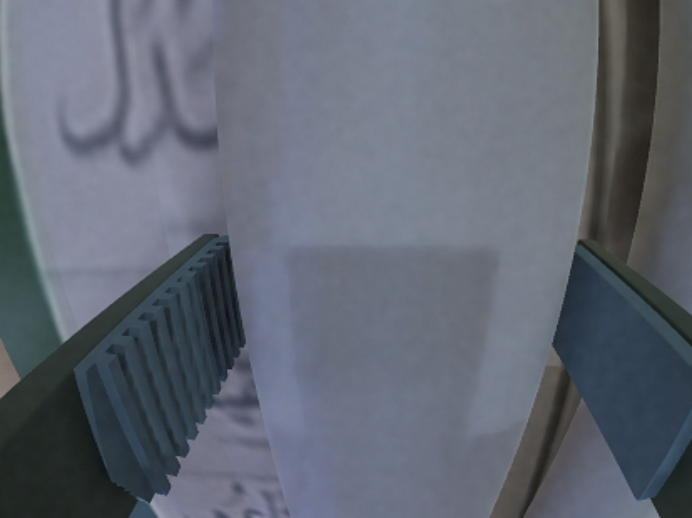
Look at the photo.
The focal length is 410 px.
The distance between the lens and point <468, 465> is 0.069 metres.
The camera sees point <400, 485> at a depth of 0.068 metres.
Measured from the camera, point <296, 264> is 0.052 metres away.
